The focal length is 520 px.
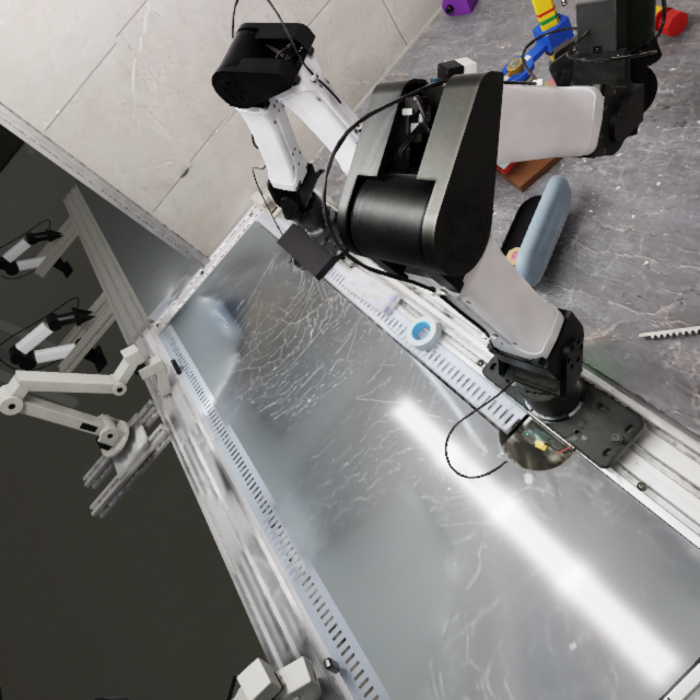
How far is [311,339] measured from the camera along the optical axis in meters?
0.96

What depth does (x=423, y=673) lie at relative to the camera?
609 mm

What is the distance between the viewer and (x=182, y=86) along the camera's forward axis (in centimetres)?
108.6

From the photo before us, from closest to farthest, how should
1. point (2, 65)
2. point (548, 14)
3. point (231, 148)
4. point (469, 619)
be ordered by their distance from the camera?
point (469, 619)
point (548, 14)
point (2, 65)
point (231, 148)

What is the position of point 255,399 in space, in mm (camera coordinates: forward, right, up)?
(976, -177, -93)

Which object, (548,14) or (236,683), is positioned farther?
(236,683)

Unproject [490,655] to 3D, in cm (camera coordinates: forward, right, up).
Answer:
(57.9, 15.6, -34.0)

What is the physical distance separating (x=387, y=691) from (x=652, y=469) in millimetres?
402

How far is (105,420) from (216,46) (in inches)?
32.11

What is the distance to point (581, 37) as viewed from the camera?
0.47 m

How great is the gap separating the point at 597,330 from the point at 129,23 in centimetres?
99.6

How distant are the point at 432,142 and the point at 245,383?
0.76m

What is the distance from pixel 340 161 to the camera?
80.8cm

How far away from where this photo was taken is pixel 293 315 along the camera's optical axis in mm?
1019

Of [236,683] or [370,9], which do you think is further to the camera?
[236,683]

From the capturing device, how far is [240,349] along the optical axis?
1.07 m

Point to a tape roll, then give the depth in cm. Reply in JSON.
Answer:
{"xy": [419, 343], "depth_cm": 79.4}

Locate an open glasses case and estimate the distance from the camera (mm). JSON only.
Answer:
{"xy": [535, 231], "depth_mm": 698}

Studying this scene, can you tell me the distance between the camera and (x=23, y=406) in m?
0.96
